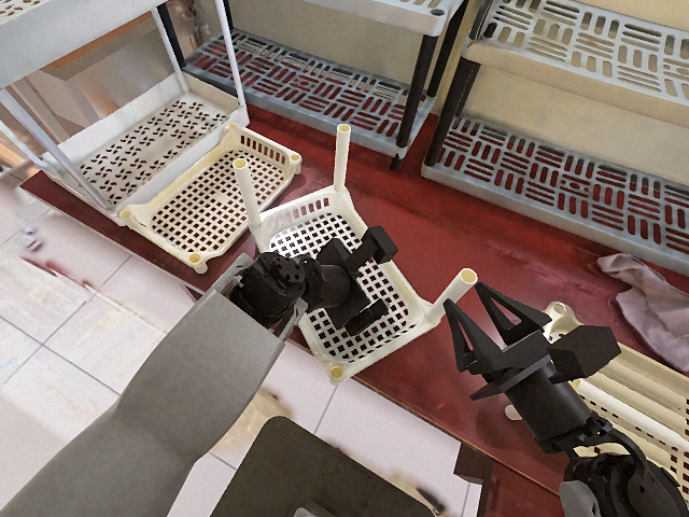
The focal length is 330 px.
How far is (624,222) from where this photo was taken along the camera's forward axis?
0.612m

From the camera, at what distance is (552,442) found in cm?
30.6

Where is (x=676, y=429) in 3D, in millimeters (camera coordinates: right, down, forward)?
(447, 231, 460)

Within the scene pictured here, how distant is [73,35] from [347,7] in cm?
36.2

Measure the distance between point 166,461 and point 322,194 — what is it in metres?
0.442

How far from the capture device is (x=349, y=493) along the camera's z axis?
81.6cm

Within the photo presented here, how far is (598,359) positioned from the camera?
0.846 feet

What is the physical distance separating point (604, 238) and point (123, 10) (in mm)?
828

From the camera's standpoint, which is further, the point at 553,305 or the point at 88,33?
the point at 553,305

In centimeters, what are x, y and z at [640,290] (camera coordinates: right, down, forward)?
(50.7, 5.5, 58.3)

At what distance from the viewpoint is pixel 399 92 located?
74.0 centimetres

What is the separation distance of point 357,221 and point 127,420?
0.438m

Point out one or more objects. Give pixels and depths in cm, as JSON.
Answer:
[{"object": "mauve cloth", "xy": [670, 330], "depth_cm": 54.5}, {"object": "white tube", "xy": [458, 289], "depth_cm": 38.1}, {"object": "cream basket", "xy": [293, 167], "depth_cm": 63.3}, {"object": "grey shoe rack", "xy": [634, 98], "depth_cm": 42.6}, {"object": "white basket", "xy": [336, 365], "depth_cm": 43.6}]

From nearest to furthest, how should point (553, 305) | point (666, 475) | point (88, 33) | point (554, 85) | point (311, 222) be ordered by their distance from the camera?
point (666, 475) → point (88, 33) → point (554, 85) → point (553, 305) → point (311, 222)

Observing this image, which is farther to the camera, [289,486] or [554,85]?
[289,486]

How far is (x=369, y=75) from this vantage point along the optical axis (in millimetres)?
765

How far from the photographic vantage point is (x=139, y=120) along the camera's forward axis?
0.714 metres

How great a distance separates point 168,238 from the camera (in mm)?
571
